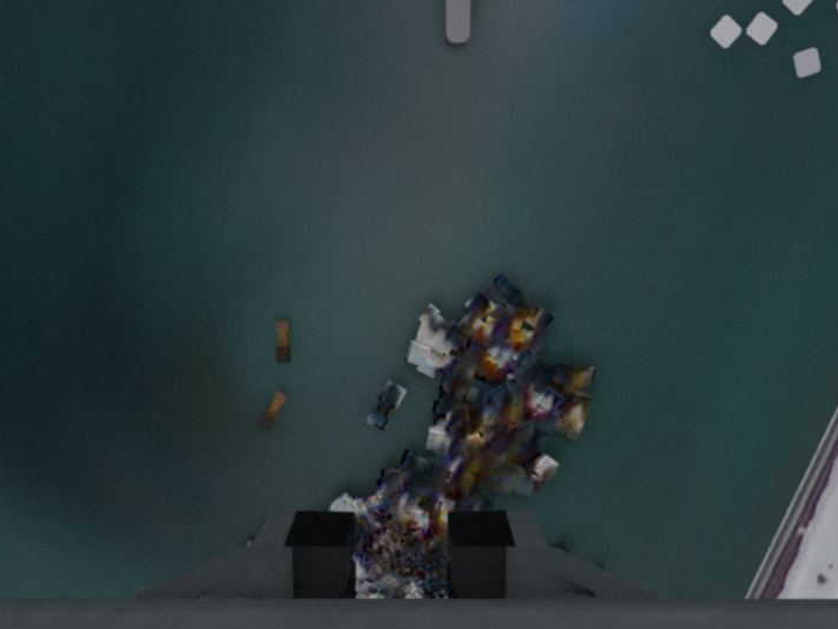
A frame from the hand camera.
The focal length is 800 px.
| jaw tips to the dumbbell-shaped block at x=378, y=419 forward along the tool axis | 8 inches |
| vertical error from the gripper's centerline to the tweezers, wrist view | up by 5 inches |
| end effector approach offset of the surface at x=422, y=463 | 8 inches |
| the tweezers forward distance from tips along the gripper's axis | 7 inches |
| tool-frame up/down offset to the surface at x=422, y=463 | down by 2 inches |
